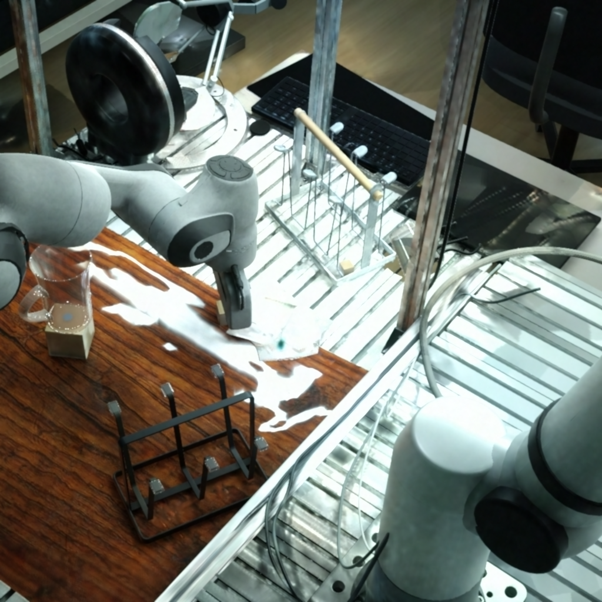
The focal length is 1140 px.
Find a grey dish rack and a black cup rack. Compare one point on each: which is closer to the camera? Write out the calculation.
Grey dish rack: pixel (303, 119), depth: about 193.0 cm
Black cup rack: pixel (210, 463), depth: about 150.5 cm
Depths: 150.5 < 193.0
Closer to the camera: black cup rack
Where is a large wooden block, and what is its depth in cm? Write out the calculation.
Location: (67, 343)
Edge pixels: (47, 345), (92, 337)
Size in pixels = sqrt((92 - 47)^2 + (345 - 337)^2) = 46 px
Real size: about 7.5 cm
Depth = focal length * real size / size in pixels = 1140 * 7.5 / 46 = 185.9 cm
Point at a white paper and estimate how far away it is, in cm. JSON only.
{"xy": [287, 333], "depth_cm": 185.4}
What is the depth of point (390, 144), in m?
2.208
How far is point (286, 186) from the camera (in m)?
2.114
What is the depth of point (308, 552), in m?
1.507
